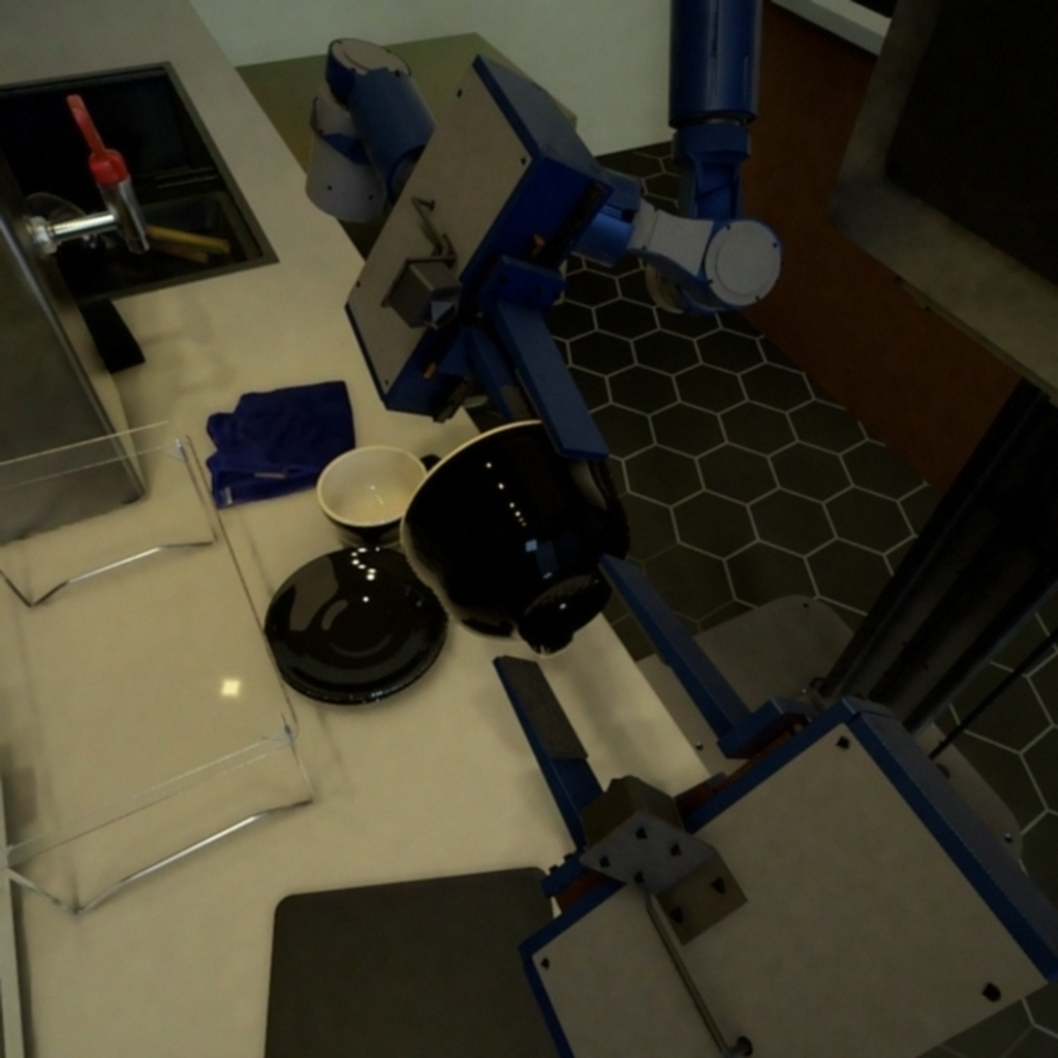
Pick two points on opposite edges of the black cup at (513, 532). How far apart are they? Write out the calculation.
Physical size: about 9.4 cm
Opposite edges: (424, 478), (611, 592)
Size in the image = sqrt((611 - 424)^2 + (592 - 478)^2) = 219 px
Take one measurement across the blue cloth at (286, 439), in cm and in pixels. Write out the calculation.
Physical size: about 15.6 cm
Opposite edges: (208, 456), (354, 425)
Size in the image = sqrt((354 - 208)^2 + (456 - 425)^2) = 149 px
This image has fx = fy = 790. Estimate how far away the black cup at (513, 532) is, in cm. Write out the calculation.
Depth = focal length * physical size / size in the image = 790 * 9.4 / 219 = 33.9 cm
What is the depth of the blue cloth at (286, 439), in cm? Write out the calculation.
Depth = focal length * physical size / size in the image = 790 * 15.6 / 149 = 82.7 cm
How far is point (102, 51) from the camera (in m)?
1.554
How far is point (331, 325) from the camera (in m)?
1.008
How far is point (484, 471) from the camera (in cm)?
32.2
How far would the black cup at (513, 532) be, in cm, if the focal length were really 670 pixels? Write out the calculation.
Depth = focal length * physical size / size in the image = 670 * 9.4 / 219 = 28.8 cm
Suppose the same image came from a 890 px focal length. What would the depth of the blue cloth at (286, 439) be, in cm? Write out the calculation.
Depth = focal length * physical size / size in the image = 890 * 15.6 / 149 = 93.2 cm
